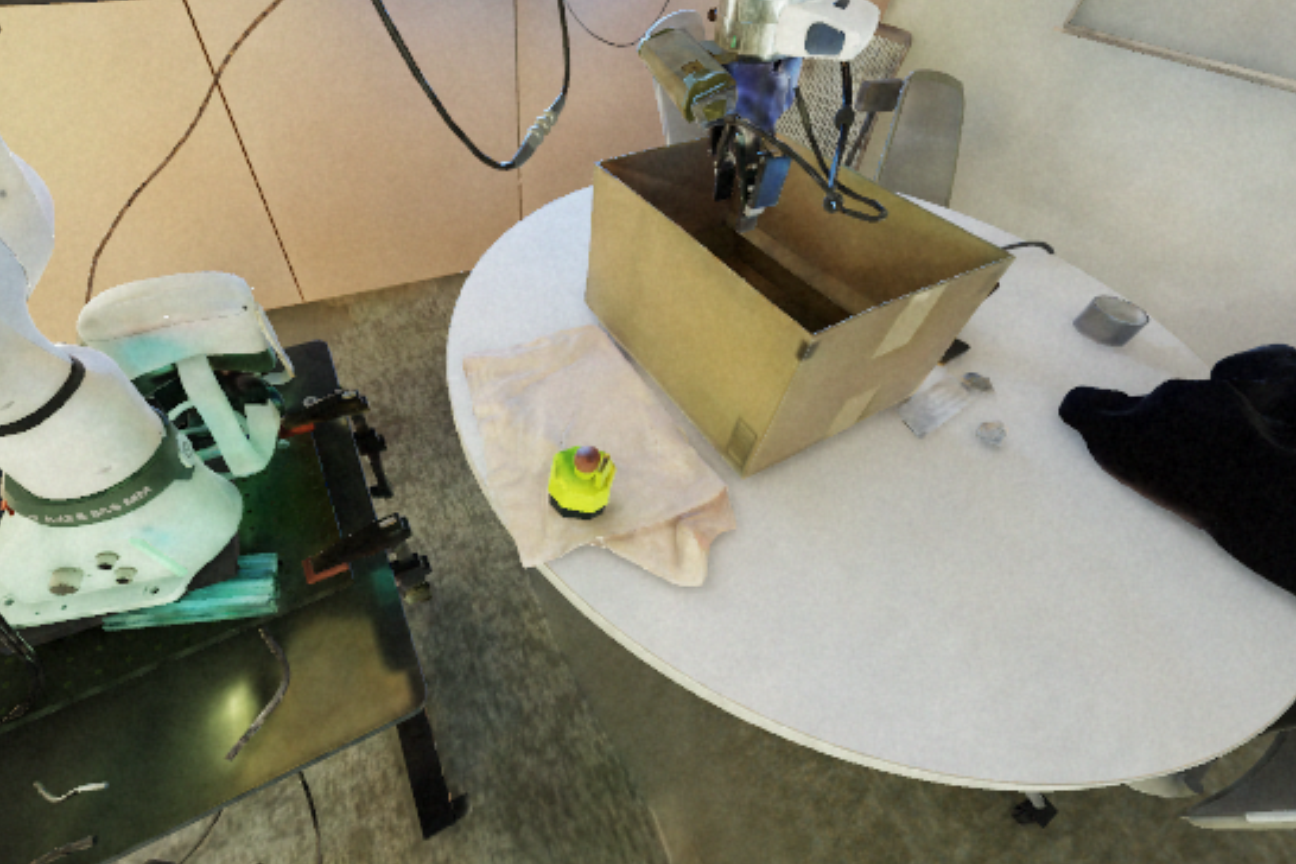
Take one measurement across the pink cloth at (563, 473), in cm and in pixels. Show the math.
Physical size ≈ 28.7 cm
Edges: (489, 491), (687, 444)
Size in the image = √((687 − 489)² + (491 − 444)²) = 204 px
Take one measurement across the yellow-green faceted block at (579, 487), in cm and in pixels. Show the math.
Physical size ≈ 9.4 cm
Edges: (574, 517), (588, 446)
Size in the image = √((588 − 574)² + (517 − 446)²) = 72 px
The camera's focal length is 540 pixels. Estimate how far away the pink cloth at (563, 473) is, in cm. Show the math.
Distance from the camera = focal length × physical size ÷ size in the image = 540 × 28.7 ÷ 204 = 76.0 cm
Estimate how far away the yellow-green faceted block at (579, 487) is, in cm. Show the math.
Distance from the camera = focal length × physical size ÷ size in the image = 540 × 9.4 ÷ 72 = 70.5 cm
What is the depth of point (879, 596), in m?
0.656
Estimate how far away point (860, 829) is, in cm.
108.3
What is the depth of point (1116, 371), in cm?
96.1
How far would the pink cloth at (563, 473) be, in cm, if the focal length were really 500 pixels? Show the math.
Distance from the camera = focal length × physical size ÷ size in the image = 500 × 28.7 ÷ 204 = 70.3 cm
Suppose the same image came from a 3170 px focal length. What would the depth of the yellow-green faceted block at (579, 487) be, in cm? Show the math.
Distance from the camera = focal length × physical size ÷ size in the image = 3170 × 9.4 ÷ 72 = 413.9 cm
